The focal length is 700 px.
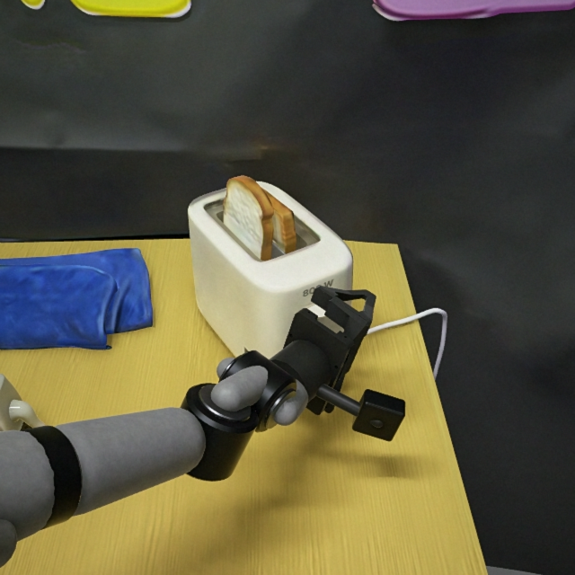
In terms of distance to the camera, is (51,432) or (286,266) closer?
(51,432)

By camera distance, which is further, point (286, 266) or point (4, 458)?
point (286, 266)

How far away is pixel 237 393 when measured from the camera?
557mm

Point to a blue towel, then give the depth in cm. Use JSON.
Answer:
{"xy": [110, 303], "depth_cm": 92.3}

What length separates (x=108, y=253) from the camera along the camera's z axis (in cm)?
105.1

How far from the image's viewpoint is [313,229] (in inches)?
32.37

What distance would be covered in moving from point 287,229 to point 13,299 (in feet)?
1.276

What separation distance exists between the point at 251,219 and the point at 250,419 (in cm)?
31.5

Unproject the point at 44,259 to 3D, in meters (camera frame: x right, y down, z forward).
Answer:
(-0.364, -0.042, 1.042)

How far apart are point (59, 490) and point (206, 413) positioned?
0.474ft

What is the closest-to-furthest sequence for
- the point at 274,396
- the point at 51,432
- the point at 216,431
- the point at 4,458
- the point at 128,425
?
the point at 4,458 < the point at 51,432 < the point at 128,425 < the point at 216,431 < the point at 274,396

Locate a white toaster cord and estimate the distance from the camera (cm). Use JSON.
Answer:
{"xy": [379, 328], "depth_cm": 92.3}

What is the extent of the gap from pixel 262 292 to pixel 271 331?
5.1cm

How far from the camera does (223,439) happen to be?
545 mm

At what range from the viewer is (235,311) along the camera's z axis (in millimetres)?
815

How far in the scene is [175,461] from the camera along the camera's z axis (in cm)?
51.0

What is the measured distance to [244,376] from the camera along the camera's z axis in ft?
1.892

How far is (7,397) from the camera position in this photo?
0.757 meters

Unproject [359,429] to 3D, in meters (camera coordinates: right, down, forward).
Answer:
(0.070, 0.138, 0.675)
